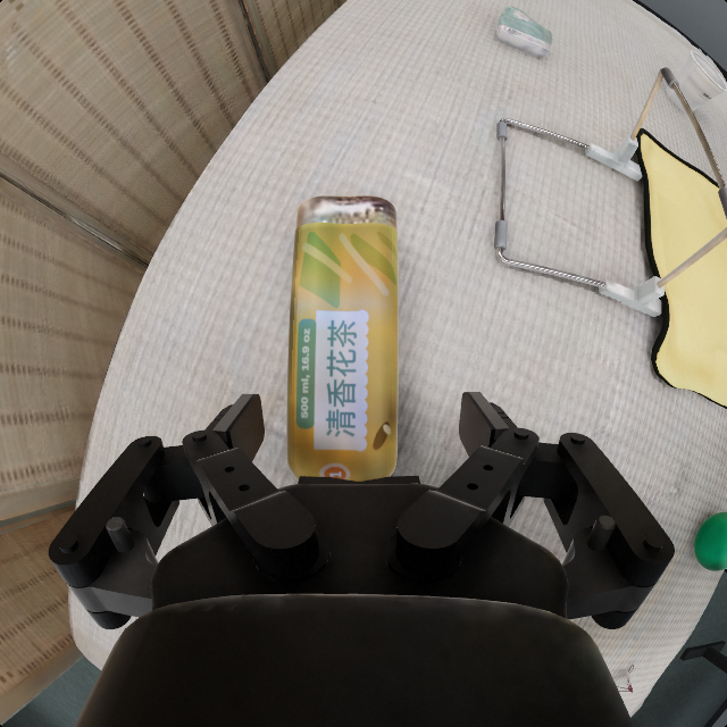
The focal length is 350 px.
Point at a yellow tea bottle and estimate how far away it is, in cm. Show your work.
Pixel: (327, 360)
Endpoints: (288, 338), (398, 338)
Size in pixels = 398 - 288 = 110 px
Real size ≈ 5.6 cm
Distance = focal length * real size / size in pixels = 350 * 5.6 / 110 = 17.8 cm
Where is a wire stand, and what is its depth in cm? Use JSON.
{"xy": [645, 295], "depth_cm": 20.6}
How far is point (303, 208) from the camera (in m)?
0.180
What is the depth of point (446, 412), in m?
0.228
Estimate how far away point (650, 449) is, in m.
0.227
